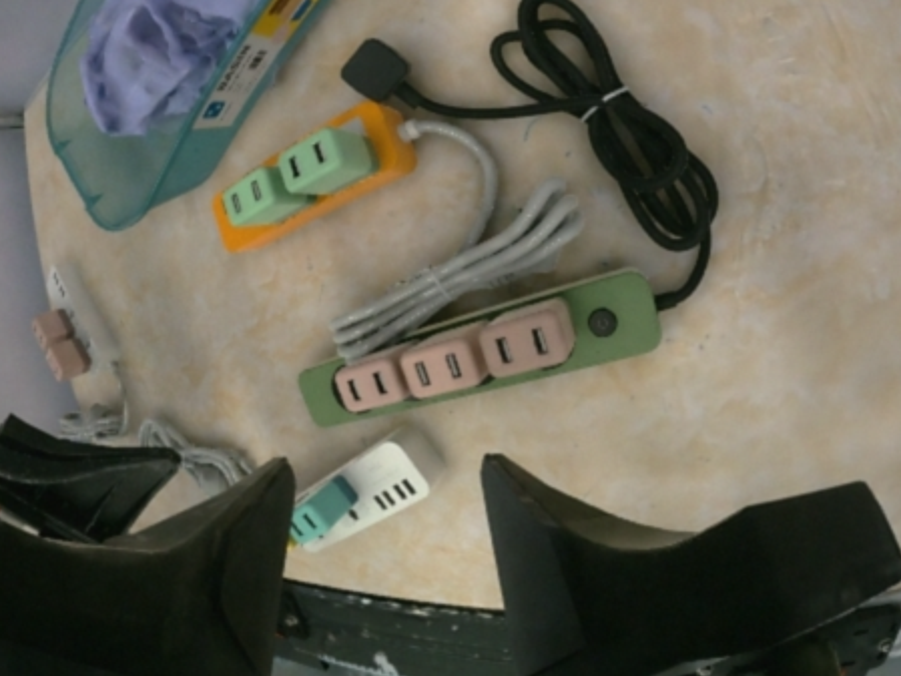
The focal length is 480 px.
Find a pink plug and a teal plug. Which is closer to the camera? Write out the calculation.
Pink plug: at (378, 382), depth: about 26.2 cm
Teal plug: at (308, 518), depth: about 32.5 cm
Comparison: 26.2 < 32.5
Closer: pink plug
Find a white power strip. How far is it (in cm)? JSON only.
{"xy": [402, 454], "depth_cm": 32.6}
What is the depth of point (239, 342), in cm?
40.3
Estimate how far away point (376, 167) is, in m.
0.26
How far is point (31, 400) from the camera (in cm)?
56.8
